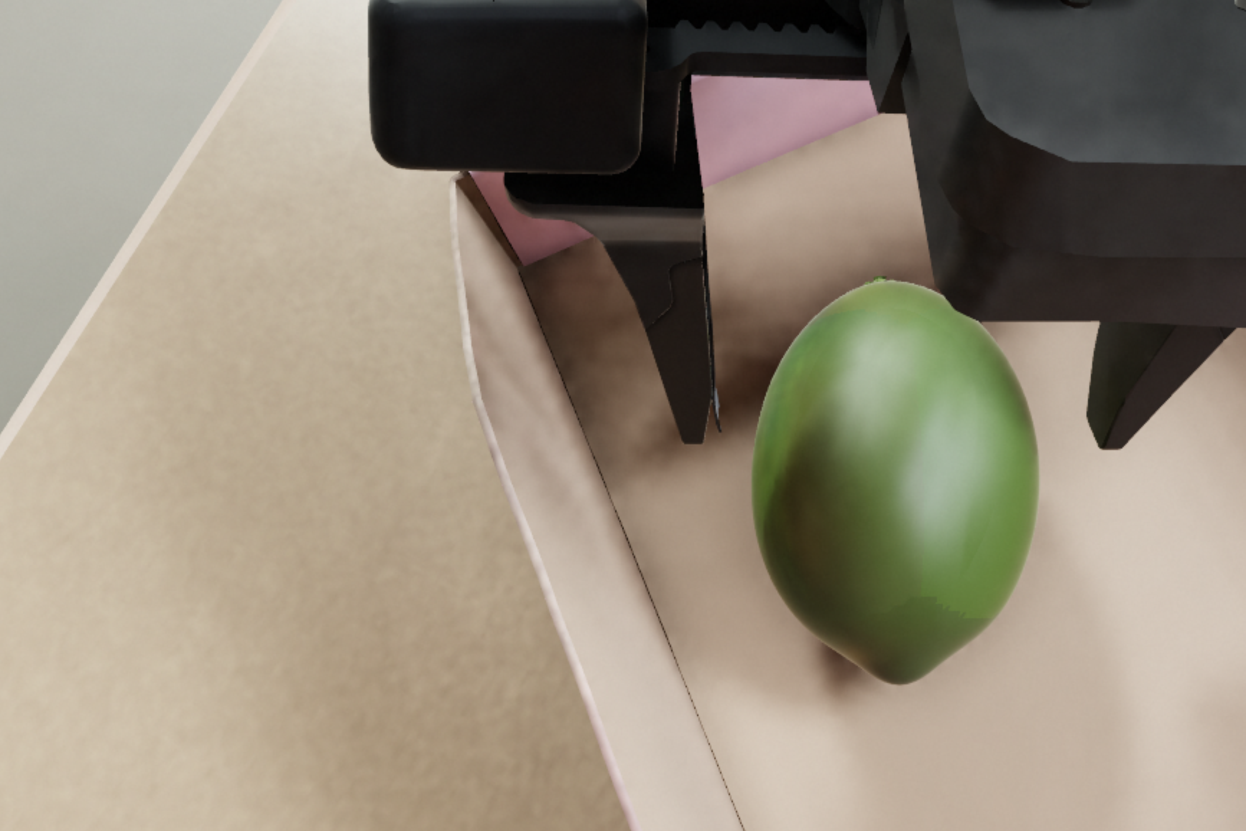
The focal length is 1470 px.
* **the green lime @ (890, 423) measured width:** 6.1 centimetres.
